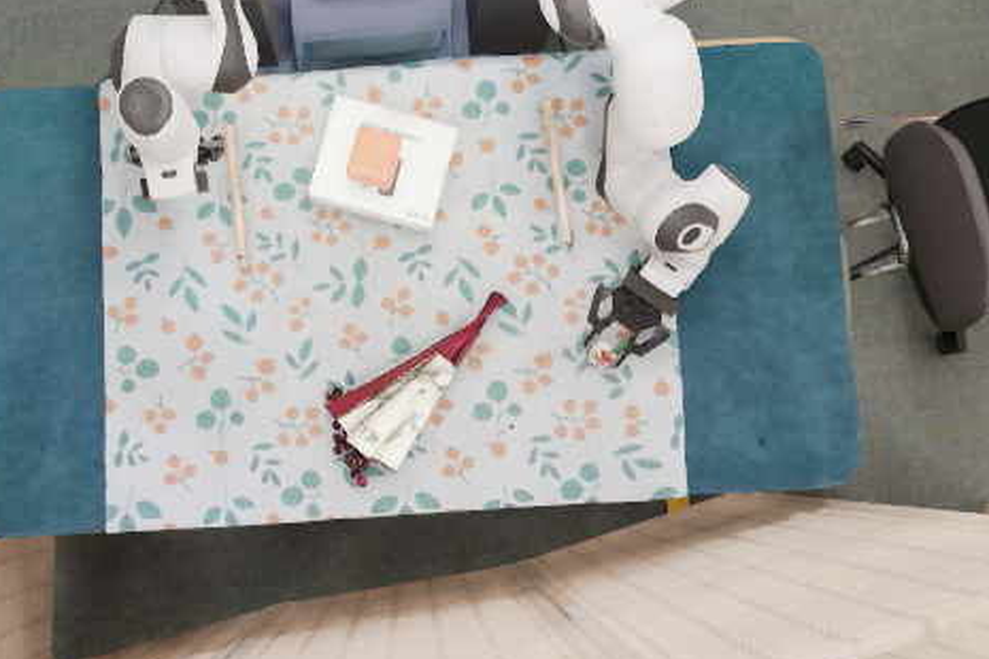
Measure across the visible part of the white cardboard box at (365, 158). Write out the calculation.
Actual span ≈ 20.3 cm
Edge pixels: (321, 146), (445, 180)
Apparent span = √((445 − 321)² + (180 − 146)²) = 129 px
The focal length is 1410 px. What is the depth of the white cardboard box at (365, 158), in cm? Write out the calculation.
Distance = focal length × actual span ÷ apparent span = 1410 × 20.3 ÷ 129 = 221.9 cm
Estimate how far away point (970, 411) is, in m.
2.952
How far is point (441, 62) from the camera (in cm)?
226.5
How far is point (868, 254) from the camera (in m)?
2.980
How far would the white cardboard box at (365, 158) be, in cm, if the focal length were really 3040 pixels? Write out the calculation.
Distance = focal length × actual span ÷ apparent span = 3040 × 20.3 ÷ 129 = 478.4 cm
